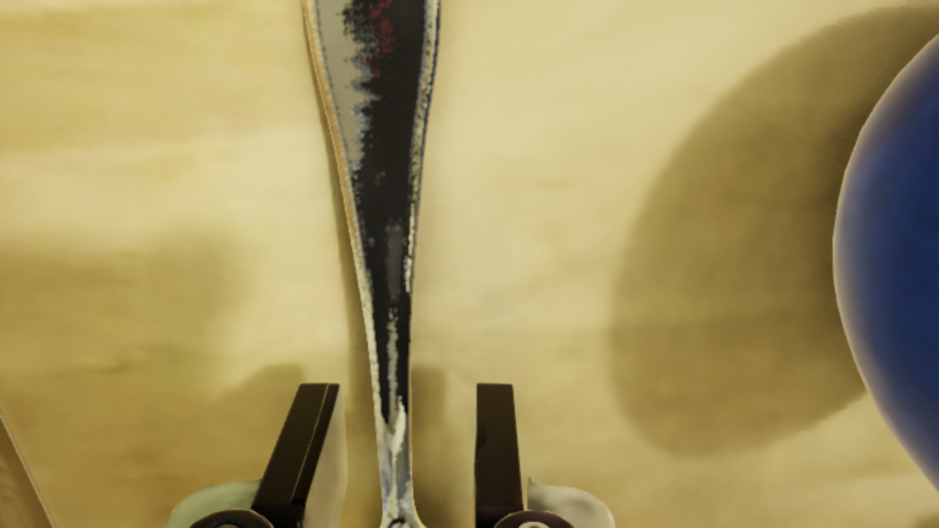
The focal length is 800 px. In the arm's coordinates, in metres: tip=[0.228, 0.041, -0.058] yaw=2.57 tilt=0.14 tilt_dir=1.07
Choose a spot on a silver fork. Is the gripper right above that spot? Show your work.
Silver fork: pixel (390, 45)
Going straight down, the gripper lands at: (416, 347)
Gap right in the picture ≈ -0.002 m
Gap up in the picture ≈ 0.062 m
Picture right, in the arm's axes = (cos(yaw), sin(yaw)) = (cos(2.57), sin(2.57)) = (-0.841, 0.541)
Picture up, in the arm's axes = (-sin(yaw), cos(yaw)) = (-0.541, -0.841)
Move = gap right · picture right + gap up · picture up = -0.002 · (-0.841, 0.541) + 0.062 · (-0.541, -0.841) = (-0.032, -0.053) m
Target = tip + move = (0.228, 0.041) + (-0.032, -0.053) = (0.196, -0.012) m
Length of the move = √((-0.032)² + (-0.053)²) = 0.062 m
Lined up (within 0.02 m)? 0.062 ≥ 0.02, so no
